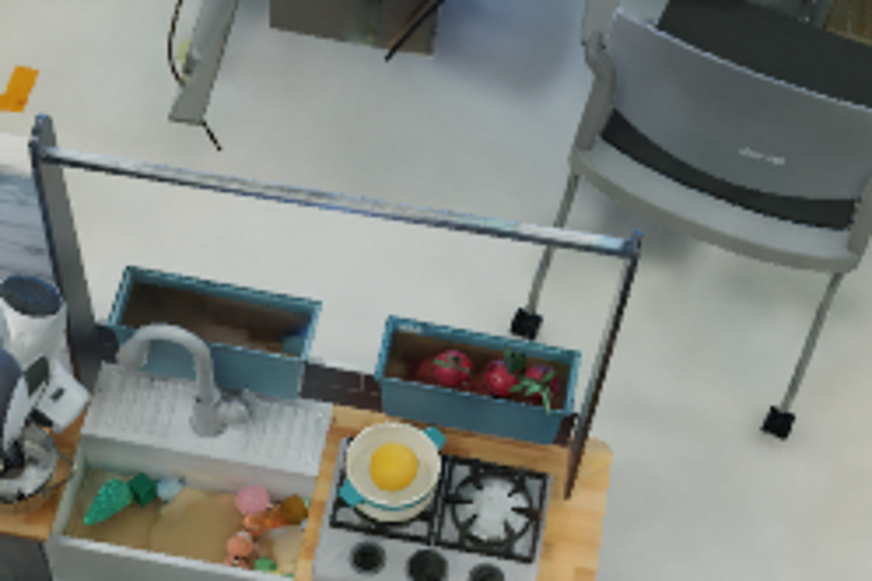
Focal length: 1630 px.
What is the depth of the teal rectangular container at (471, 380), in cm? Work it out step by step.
Physical size ≈ 26.0 cm
Opposite edges: (378, 363), (573, 400)
Size in pixels = √((573 - 378)² + (400 - 363)²) = 198 px
Depth = focal length × physical size / size in pixels = 1630 × 26.0 / 198 = 214.0 cm
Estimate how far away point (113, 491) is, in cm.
222.1
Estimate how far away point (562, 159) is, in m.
3.254
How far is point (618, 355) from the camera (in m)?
3.048
